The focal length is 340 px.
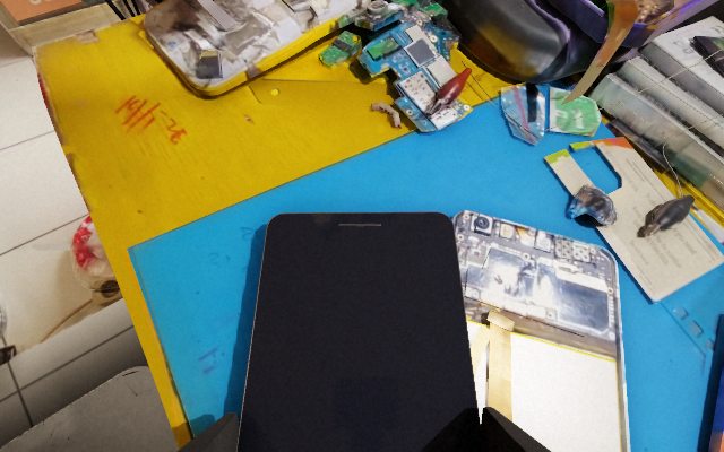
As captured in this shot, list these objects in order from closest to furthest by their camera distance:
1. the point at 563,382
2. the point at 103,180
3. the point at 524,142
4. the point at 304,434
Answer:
the point at 304,434
the point at 563,382
the point at 103,180
the point at 524,142

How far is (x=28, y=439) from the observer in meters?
0.456

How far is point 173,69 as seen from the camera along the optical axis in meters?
0.188

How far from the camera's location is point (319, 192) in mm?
163

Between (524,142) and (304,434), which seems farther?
(524,142)

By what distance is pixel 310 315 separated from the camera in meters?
0.123

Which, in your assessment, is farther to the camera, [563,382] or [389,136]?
[389,136]

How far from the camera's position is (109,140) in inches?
6.52

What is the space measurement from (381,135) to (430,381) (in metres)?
0.123

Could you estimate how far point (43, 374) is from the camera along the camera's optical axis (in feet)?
2.298

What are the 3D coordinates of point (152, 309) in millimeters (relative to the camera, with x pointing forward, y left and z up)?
(135, 83, -33)

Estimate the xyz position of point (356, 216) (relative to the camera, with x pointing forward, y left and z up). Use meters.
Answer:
(0.140, 0.002, 0.004)

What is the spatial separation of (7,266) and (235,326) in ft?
3.281

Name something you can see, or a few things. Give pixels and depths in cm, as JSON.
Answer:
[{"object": "blue circuit board", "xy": [421, 68], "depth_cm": 19.3}, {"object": "loose orange flex cable", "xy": [621, 12], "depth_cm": 15.7}]

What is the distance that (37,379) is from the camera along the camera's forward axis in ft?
2.285

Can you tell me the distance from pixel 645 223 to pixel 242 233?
19.7 cm

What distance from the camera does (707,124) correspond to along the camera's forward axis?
16.8cm

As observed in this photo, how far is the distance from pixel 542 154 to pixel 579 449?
137 mm
